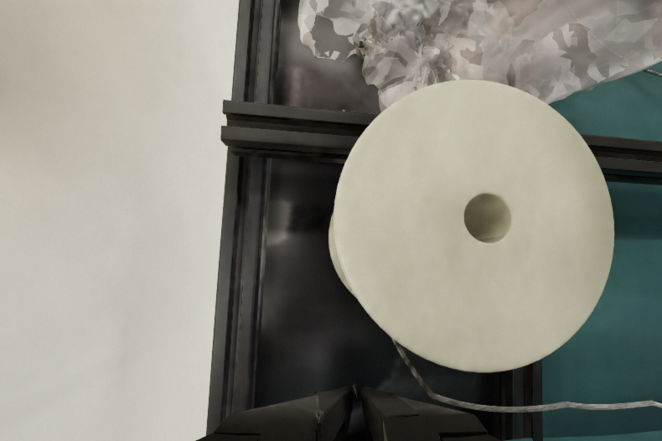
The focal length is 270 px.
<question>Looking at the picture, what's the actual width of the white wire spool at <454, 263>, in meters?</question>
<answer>0.099 m, roughly.</answer>
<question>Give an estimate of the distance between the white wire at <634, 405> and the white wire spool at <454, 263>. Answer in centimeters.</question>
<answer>Looks like 9.8 cm.</answer>
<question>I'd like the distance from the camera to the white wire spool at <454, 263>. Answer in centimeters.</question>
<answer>8.8 cm from the camera.</answer>
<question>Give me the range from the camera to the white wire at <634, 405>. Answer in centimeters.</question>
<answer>I'd say 10.6 cm.</answer>
